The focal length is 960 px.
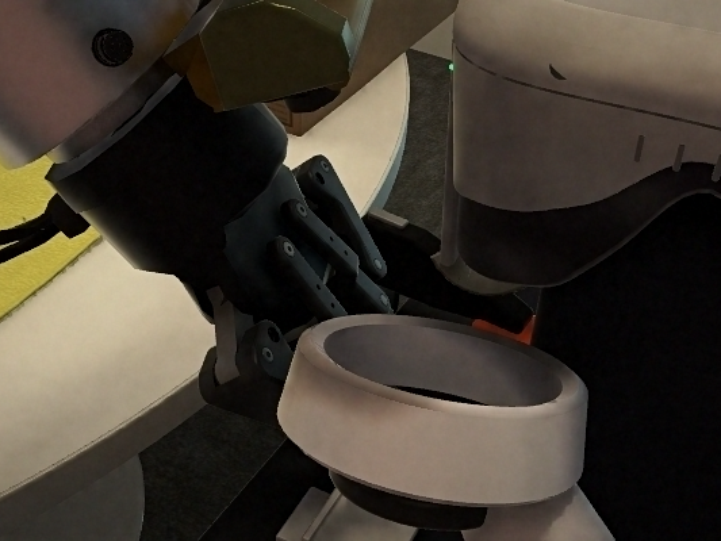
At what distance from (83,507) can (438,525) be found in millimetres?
1226

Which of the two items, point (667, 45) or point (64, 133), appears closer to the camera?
point (667, 45)

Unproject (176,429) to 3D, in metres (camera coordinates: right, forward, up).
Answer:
(-0.289, 1.514, -0.249)

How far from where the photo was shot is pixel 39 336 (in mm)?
608

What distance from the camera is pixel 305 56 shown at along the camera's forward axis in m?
0.248

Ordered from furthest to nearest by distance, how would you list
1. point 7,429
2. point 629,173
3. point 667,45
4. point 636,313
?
point 7,429 > point 636,313 > point 629,173 > point 667,45

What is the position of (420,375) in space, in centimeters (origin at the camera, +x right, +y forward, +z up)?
(1.9, 31.2, -3.4)

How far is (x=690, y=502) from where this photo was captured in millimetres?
327

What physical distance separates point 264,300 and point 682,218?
141 millimetres

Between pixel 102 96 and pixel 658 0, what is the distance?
0.161m

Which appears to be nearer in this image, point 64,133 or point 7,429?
point 64,133

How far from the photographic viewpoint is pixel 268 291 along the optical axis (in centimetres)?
33.8

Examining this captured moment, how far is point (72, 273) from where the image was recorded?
659 mm

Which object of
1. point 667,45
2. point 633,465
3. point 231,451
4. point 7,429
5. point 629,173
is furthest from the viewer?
point 231,451

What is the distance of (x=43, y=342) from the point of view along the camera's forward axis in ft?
1.980

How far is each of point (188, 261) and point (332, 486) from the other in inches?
4.74

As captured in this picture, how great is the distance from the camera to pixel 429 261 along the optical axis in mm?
441

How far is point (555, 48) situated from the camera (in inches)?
9.27

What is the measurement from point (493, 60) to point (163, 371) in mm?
391

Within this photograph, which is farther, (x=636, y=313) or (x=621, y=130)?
(x=636, y=313)

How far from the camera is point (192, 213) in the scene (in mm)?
315

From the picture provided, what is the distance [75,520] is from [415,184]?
1.061 m

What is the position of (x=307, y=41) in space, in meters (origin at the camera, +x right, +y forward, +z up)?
(-0.013, 0.245, 0.058)
